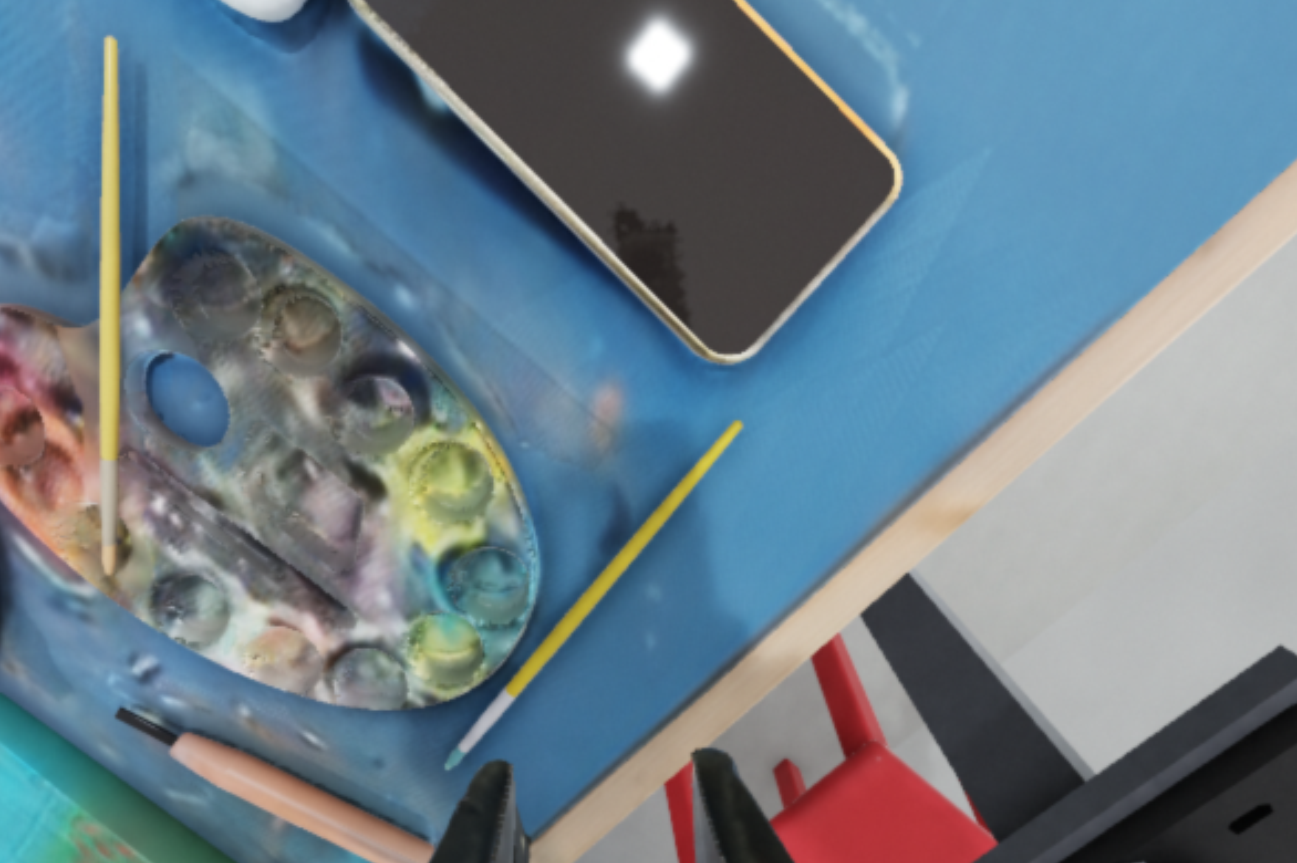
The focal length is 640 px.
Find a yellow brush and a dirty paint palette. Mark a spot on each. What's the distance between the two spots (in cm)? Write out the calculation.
Yellow brush: at (111, 122), depth ≈ 18.6 cm
Dirty paint palette: at (268, 549), depth ≈ 22.4 cm
Offset across the image ≈ 13.5 cm
Depth offset = 22.4 - 18.6 = 3.8 cm
Straight-line distance = √(offset across the image² + depth offset²) = √(13.5² + 3.8²) = 14.0 cm
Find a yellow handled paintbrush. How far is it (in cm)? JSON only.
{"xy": [552, 645], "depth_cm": 22.3}
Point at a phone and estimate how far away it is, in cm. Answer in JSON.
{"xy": [651, 38], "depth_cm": 16.8}
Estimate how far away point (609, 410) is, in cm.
20.7
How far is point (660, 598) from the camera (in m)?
0.222
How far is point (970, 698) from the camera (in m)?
0.327
